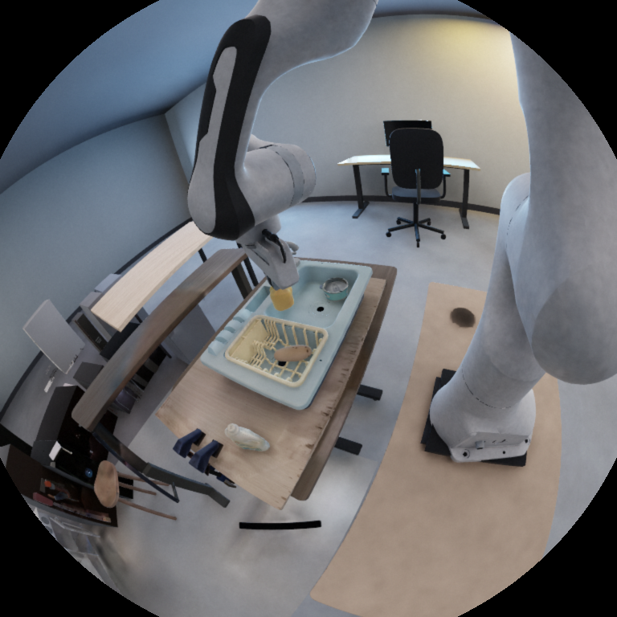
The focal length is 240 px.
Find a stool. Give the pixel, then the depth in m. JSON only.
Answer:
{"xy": [110, 480], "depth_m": 0.532}

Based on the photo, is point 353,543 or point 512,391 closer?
point 512,391

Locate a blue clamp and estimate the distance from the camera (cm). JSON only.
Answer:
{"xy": [202, 463], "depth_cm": 33.0}

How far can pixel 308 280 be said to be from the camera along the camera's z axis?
2.200 ft

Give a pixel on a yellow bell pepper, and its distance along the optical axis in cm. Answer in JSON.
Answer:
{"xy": [282, 296], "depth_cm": 47.9}

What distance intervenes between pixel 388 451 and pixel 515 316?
0.976ft

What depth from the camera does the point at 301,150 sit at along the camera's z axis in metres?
0.265

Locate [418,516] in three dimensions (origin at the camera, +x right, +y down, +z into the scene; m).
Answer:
(0.173, 0.326, 0.239)

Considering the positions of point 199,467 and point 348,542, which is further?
point 199,467

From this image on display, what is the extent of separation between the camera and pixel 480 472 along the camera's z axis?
0.836ft

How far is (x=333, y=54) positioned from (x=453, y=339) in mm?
562

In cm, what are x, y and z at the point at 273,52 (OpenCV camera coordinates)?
(-2.7, -20.1, 10.5)

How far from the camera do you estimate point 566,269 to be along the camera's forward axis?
0.209 feet

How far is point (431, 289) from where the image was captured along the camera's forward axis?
0.613 m

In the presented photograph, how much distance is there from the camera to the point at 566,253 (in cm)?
6.4

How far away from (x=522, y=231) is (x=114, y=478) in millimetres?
1263

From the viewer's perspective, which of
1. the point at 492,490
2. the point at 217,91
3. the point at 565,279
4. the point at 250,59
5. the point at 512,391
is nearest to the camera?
the point at 565,279

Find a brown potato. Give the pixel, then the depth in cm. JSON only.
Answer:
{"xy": [287, 353], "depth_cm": 45.0}

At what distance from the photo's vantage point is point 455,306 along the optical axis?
21.47 inches

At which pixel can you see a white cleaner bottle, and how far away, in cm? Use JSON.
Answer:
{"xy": [249, 437], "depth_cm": 32.9}

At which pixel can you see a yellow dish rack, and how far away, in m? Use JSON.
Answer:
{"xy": [255, 339], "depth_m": 0.492}

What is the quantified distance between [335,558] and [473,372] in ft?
1.134

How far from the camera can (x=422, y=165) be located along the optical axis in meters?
1.567
